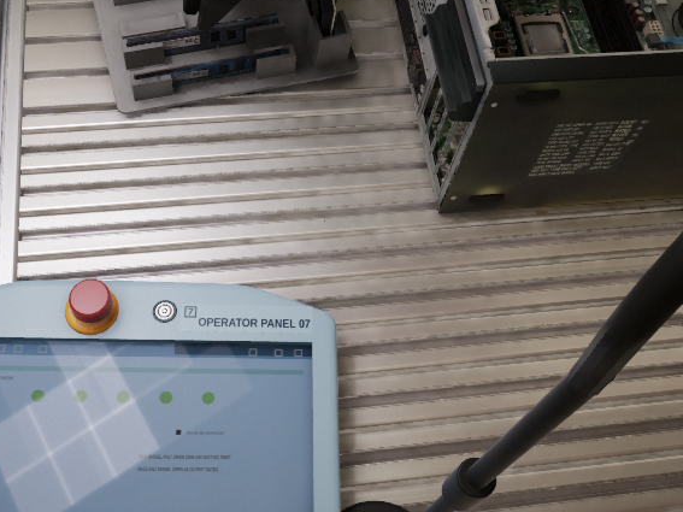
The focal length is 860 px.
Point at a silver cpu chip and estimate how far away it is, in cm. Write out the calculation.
Position in the image: (542, 35)
Endpoints: (526, 40), (563, 38)
Apparent size = sqrt((563 - 526)^2 + (40 - 38)^2) = 37 px
True size ≈ 3.4 cm
Depth = focal length * true size / apparent size = 860 * 3.4 / 37 = 79.0 cm
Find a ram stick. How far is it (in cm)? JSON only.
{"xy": [227, 33], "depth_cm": 75.7}
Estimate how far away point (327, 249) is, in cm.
68.8
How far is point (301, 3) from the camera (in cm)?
80.5
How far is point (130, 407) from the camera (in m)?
0.586
